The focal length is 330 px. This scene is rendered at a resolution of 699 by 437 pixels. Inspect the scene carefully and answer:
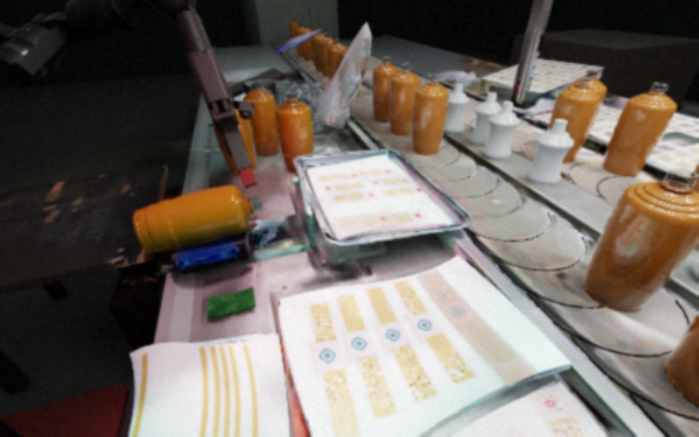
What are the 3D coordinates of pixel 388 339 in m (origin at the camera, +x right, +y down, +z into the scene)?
(0.051, 0.158, 0.436)

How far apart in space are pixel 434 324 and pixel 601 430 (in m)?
0.195

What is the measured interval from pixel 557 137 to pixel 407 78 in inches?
16.47

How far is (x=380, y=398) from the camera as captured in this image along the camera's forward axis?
0.369 meters

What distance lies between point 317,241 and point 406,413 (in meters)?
0.327

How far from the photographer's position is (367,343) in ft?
1.405

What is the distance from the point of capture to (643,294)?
42.2cm

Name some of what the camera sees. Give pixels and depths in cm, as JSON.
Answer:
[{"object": "printed label sheet", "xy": [369, 385], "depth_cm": 38.0}, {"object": "amber bottle", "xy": [665, 227], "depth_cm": 36.9}, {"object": "green sponge", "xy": [236, 302], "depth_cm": 49.8}, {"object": "white bottle", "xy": [548, 152], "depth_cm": 69.1}]

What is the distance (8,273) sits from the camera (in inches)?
33.03

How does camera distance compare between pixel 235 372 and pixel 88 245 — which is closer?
pixel 235 372

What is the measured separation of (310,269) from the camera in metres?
0.563

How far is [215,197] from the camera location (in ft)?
1.751

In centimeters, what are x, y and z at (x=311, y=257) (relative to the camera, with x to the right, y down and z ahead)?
(-6.6, 6.9, 58.8)

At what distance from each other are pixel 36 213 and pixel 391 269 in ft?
3.918

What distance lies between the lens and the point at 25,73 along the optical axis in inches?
24.44

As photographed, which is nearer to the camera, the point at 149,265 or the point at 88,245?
the point at 88,245

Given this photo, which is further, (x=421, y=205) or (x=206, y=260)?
(x=421, y=205)

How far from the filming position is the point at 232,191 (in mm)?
544
